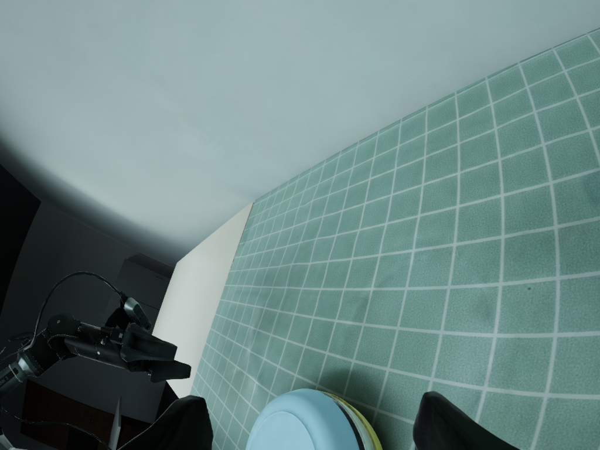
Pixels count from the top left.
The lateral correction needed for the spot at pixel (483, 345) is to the right.
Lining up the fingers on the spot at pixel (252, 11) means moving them 6.1 centimeters left and 28.1 centimeters up.
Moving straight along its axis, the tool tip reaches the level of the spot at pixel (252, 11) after 26.0 centimeters.
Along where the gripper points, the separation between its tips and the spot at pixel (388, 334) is 17.3 centimeters.
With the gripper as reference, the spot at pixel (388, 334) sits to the right.
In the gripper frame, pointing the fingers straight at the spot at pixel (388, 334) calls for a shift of 7.9 centimeters right and 7.0 centimeters down.
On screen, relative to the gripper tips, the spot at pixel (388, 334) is higher.
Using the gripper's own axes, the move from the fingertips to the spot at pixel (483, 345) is 13.0 centimeters right, 4.4 centimeters down and 9.4 centimeters forward.
